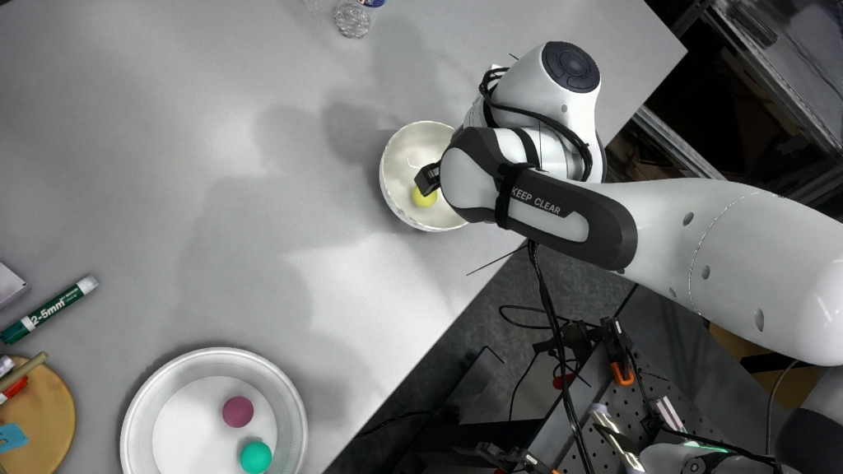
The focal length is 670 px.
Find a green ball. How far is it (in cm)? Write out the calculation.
Position in the image: (257, 463)
Edges: (239, 457), (271, 457)
Apparent size = 271 - 239 = 32 px
Real size ~ 3.9 cm
Depth = focal length * real size / apparent size = 670 * 3.9 / 32 = 81.7 cm
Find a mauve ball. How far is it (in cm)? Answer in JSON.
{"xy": [239, 411], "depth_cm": 84.8}
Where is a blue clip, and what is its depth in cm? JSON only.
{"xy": [11, 434], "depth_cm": 59.7}
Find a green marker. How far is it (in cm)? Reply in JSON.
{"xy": [62, 303], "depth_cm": 83.1}
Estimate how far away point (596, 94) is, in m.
0.700
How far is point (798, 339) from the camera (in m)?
0.445
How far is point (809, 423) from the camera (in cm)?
45.2
